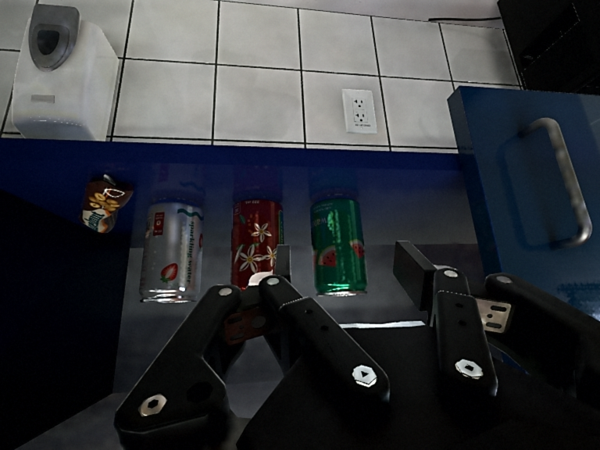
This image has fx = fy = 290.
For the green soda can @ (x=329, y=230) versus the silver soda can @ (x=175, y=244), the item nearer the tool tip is the green soda can.
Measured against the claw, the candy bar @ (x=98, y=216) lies left.
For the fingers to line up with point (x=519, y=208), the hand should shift 6 inches right.
